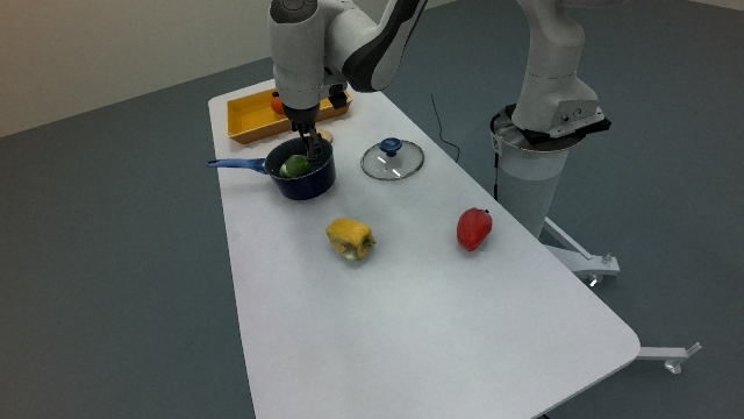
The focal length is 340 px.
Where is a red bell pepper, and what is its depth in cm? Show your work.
Location: (471, 239)
Edge pixels: (470, 251), (477, 208)
Size in the image = sqrt((477 - 470)^2 + (251 - 208)^2) = 44 px
Physical size: about 8.5 cm
Depth = focal length * physical size / size in the image = 340 * 8.5 / 44 = 65.7 cm
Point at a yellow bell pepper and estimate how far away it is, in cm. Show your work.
Location: (357, 233)
Edge pixels: (334, 220), (367, 252)
Size in the image = sqrt((367 - 334)^2 + (252 - 220)^2) = 46 px
Physical size: about 9.7 cm
Depth = focal length * physical size / size in the image = 340 * 9.7 / 46 = 71.7 cm
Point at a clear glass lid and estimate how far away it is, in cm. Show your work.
Location: (410, 160)
Edge pixels: (361, 159), (424, 159)
Size in the image = 424 - 361 = 63 px
Physical size: about 16.8 cm
Depth = focal length * physical size / size in the image = 340 * 16.8 / 63 = 90.7 cm
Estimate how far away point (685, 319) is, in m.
1.24
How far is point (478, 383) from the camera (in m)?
0.51
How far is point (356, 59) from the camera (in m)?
0.53
